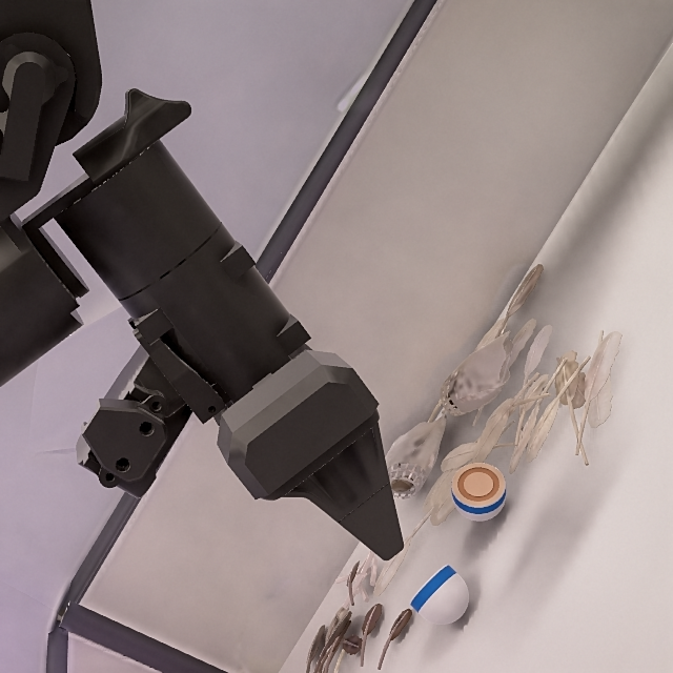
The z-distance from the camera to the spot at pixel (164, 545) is seventy-eight centimetres.
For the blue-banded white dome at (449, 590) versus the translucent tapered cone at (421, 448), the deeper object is the translucent tapered cone.
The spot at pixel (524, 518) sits sixty-four centimetres from the camera.
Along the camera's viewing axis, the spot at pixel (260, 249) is seventy-five centimetres out.
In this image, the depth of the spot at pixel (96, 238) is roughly fifty-six centimetres.
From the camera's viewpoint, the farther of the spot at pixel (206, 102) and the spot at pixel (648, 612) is the spot at pixel (206, 102).
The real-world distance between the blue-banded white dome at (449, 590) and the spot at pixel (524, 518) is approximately five centimetres.
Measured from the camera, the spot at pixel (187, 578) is seventy-eight centimetres away.
